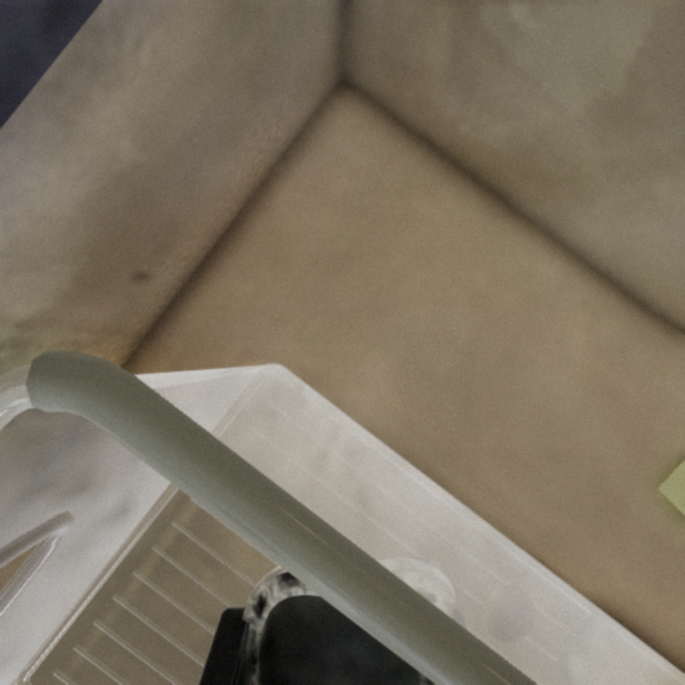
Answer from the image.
Q1. What's the depth to the spot at <316, 268>?
[A] 24.5 cm
[B] 9.6 cm
[C] 6.0 cm
[D] 15.3 cm
A1. [D]

Q2. What's the depth to the spot at <314, 191>?
[A] 15.3 cm
[B] 25.2 cm
A2. [A]

Q3. What's the depth to the spot at <431, 368>?
[A] 32.3 cm
[B] 15.4 cm
A3. [B]

